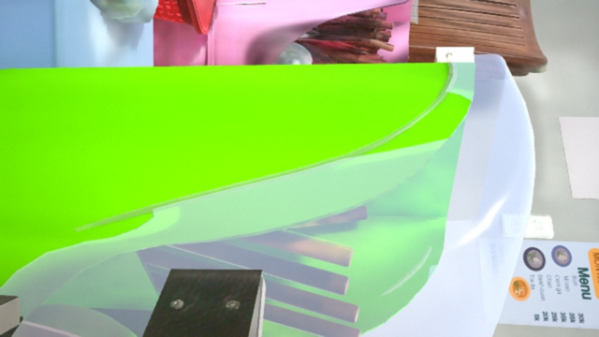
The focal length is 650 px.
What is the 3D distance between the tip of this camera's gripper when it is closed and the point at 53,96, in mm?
84

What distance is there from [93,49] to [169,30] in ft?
0.918

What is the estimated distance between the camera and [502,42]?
1.659m

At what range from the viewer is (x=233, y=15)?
23.75 inches

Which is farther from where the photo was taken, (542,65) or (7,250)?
(542,65)

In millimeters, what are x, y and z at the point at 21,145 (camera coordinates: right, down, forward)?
(-97, -8, 228)

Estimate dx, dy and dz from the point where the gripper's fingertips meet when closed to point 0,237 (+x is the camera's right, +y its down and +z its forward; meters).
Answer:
(-0.020, 0.036, 0.047)

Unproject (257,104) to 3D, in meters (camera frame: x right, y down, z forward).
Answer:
(-0.015, -0.023, 0.231)

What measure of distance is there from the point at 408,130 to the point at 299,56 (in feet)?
1.335

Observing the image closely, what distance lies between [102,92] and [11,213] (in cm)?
5.6

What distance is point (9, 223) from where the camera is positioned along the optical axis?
0.209 m

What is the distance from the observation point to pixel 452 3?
1769 mm

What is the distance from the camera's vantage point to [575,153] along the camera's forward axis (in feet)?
5.542

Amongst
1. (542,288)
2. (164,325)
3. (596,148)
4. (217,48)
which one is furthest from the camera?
(596,148)

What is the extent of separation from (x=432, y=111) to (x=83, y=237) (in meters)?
0.122

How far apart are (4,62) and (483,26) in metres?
1.572

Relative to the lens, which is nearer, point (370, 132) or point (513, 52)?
point (370, 132)

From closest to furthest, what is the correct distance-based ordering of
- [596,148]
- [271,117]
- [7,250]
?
[7,250] → [271,117] → [596,148]

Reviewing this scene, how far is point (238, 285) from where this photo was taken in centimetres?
17.6

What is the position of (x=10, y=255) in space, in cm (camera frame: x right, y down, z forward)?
(-9.1, 2.7, 20.5)

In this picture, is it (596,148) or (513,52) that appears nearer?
(513,52)

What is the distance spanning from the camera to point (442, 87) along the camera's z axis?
231 mm

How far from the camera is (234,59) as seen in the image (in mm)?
606

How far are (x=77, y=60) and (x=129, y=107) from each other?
0.108m

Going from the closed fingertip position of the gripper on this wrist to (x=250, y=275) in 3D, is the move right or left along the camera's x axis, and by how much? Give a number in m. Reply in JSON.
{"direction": "right", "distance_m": 0.061}

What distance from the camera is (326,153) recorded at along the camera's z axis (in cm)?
21.6

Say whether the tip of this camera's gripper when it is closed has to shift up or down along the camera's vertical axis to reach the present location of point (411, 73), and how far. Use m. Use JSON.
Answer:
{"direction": "up", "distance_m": 0.020}
